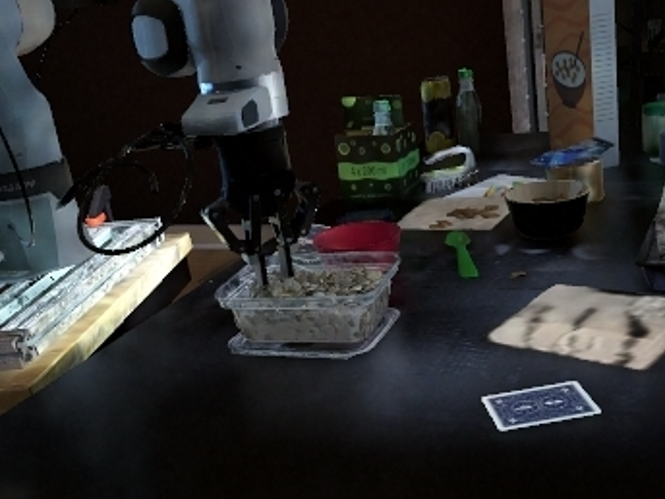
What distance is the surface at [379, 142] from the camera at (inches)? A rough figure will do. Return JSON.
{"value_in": 57}
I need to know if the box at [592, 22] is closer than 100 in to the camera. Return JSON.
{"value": true}
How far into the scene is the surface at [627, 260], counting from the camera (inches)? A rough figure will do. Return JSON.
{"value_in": 42}
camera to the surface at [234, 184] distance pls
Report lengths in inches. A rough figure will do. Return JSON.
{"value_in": 37}
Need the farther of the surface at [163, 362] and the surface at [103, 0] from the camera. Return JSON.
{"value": "surface at [103, 0]"}
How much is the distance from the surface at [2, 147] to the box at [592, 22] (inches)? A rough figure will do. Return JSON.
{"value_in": 36}
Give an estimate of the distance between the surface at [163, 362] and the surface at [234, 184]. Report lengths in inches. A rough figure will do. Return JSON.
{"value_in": 8}
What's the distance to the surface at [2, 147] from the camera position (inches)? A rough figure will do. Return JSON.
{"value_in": 46}
